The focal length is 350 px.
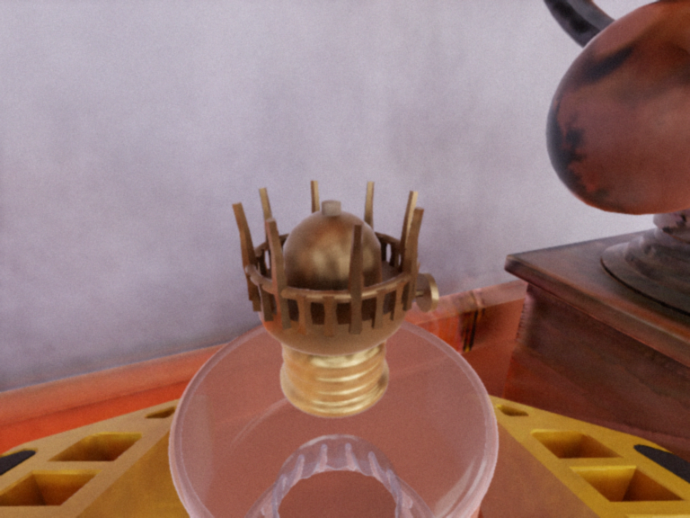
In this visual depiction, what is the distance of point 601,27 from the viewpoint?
69 mm

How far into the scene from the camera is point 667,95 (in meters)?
0.04

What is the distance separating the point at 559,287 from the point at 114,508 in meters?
0.12

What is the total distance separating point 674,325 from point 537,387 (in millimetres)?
53

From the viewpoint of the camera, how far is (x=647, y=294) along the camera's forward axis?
9.4 centimetres

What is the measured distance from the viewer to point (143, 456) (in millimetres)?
61

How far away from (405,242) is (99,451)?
0.07 m

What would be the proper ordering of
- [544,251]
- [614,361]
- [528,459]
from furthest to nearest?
[544,251], [614,361], [528,459]

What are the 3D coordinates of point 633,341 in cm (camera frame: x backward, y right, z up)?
(-9.3, 7.8, -2.2)

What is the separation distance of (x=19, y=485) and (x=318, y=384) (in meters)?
0.05

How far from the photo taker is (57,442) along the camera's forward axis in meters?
0.07

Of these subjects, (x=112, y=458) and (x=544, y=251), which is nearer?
(x=112, y=458)

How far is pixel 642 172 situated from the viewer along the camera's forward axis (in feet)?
0.13

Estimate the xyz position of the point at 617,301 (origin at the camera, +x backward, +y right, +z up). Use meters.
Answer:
(-0.092, 0.072, -0.011)

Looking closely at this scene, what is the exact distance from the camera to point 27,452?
2.43 inches

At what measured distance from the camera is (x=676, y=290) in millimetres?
91

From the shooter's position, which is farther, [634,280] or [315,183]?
[634,280]

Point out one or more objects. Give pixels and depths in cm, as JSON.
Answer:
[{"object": "brass burner", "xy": [307, 283], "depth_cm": 5.8}]
